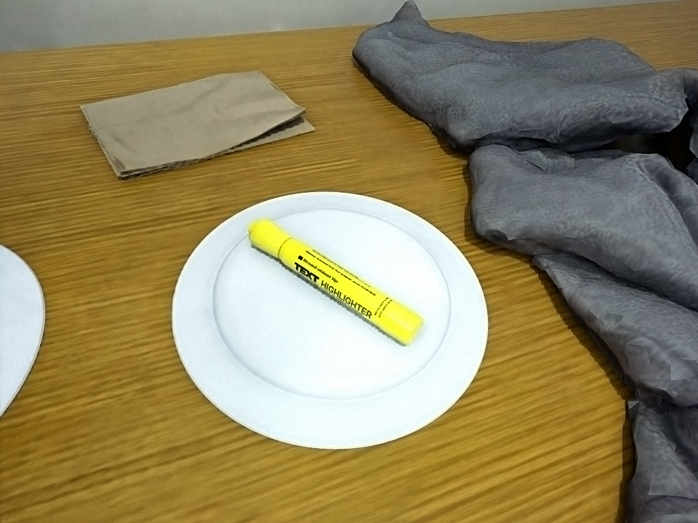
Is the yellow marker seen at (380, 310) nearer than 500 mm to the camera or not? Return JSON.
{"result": true}
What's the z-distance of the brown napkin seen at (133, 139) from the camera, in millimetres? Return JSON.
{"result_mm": 370}
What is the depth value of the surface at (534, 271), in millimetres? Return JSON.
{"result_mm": 317}
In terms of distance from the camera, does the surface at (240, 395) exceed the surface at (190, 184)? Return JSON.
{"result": false}
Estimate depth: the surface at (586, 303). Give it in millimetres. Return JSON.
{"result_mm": 272}
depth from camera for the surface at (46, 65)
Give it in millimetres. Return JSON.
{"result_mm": 443}
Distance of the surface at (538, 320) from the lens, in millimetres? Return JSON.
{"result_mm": 290}
